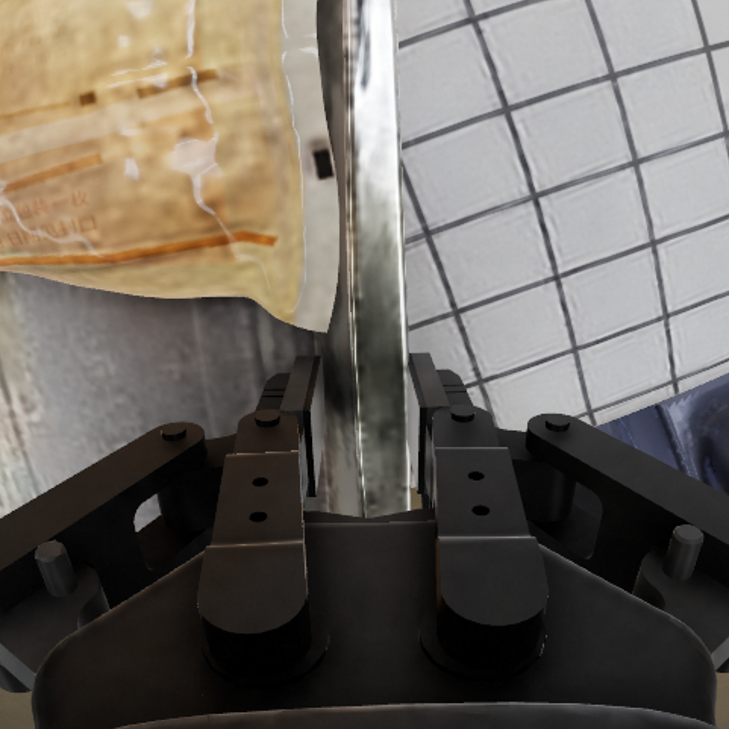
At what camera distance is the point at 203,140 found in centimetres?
11.3

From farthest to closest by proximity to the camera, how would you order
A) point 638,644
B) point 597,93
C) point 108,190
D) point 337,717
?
point 597,93 → point 108,190 → point 638,644 → point 337,717

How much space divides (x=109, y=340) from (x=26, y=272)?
0.035 metres

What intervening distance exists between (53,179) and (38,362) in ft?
0.242

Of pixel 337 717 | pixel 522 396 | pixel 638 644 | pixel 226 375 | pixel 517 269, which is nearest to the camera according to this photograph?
pixel 337 717

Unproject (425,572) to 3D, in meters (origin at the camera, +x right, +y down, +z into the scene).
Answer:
(0.008, 0.028, 0.075)

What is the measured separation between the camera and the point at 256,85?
114 mm

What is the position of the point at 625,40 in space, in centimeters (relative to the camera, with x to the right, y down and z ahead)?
(10.4, -12.7, 19.0)

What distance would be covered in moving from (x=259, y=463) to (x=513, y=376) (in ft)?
0.650

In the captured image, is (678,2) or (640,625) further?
(678,2)

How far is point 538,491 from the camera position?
0.110 metres

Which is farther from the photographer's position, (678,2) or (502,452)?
(678,2)

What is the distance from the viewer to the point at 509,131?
213 mm

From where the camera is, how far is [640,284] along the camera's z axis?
9.54 inches

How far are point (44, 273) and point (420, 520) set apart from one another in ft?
0.352

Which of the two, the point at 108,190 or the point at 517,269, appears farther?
the point at 517,269

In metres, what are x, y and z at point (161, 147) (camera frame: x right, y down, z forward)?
(-0.043, -0.045, 0.111)

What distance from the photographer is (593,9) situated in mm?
186

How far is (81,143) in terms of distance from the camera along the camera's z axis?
10.7 centimetres

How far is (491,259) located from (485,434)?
14.8 cm

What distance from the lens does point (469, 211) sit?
0.757ft

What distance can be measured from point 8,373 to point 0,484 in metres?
0.048

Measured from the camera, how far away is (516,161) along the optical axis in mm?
219
